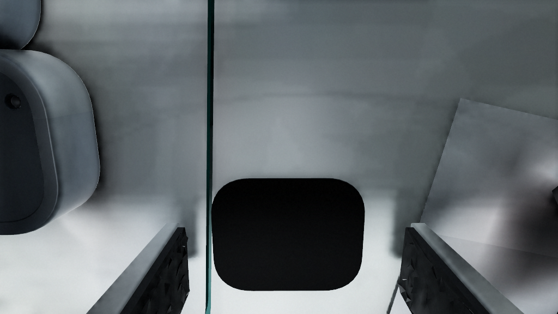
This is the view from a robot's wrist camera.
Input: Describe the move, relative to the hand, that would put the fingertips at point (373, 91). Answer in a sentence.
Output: That's 25 millimetres right, 50 millimetres up and 15 millimetres forward.
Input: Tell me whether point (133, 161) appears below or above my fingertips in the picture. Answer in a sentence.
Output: Point (133, 161) appears above the fingertips in the picture.
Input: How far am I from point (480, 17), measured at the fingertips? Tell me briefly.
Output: Roughly 92 millimetres.
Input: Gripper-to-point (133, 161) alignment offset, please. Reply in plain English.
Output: 53 millimetres left and 27 millimetres up in the end effector's frame.
